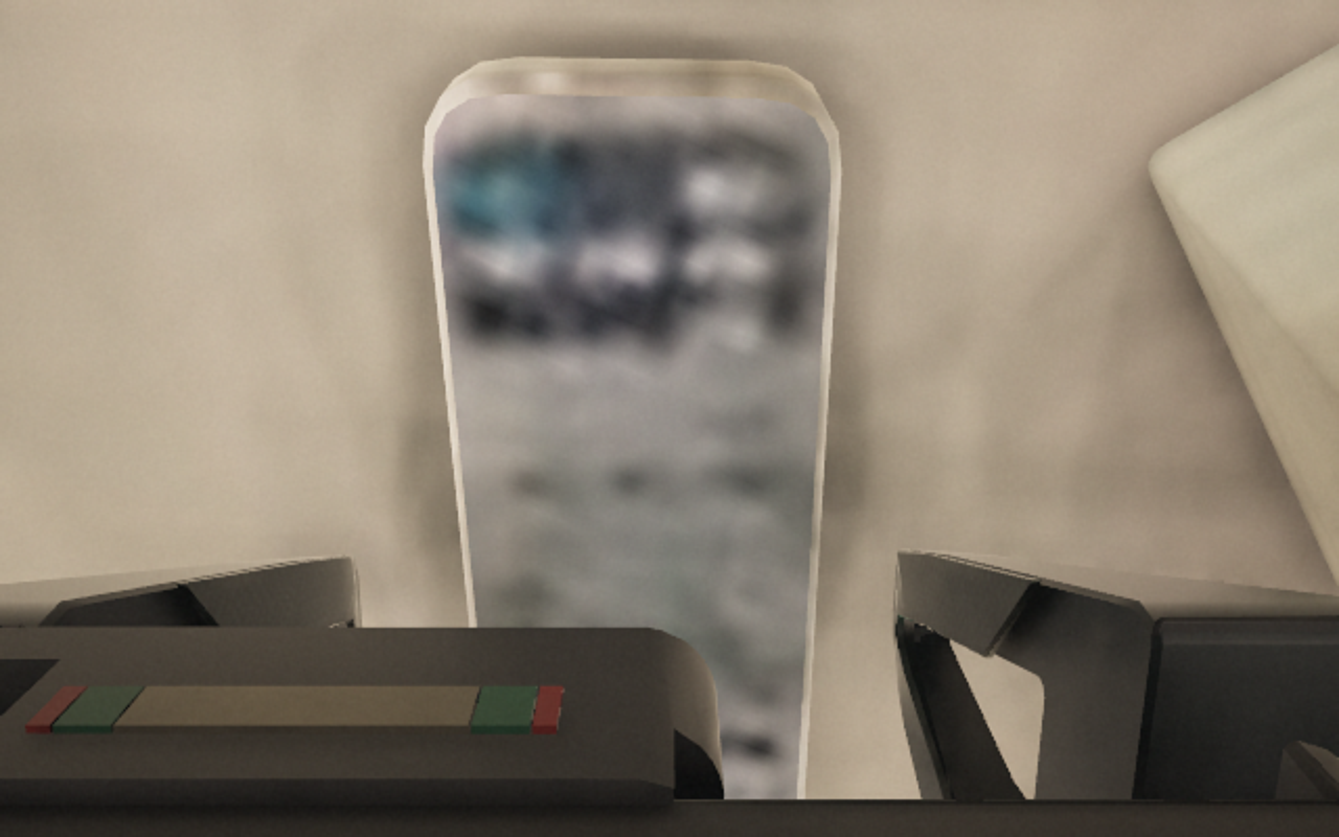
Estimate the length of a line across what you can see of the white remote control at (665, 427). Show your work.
Real size ≈ 4.6 cm
Opposite edges: (450, 425), (826, 430)
Size in pixels = √((826 − 450)² + (430 − 425)²) = 376 px
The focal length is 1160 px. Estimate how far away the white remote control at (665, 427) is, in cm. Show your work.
Depth = focal length × real size / size in pixels = 1160 × 4.6 / 376 = 14.2 cm
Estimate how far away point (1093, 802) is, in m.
0.07
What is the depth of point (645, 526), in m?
0.15
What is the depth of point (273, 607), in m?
0.13
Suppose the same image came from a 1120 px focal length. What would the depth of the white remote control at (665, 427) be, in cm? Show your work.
Depth = focal length × real size / size in pixels = 1120 × 4.6 / 376 = 13.7 cm
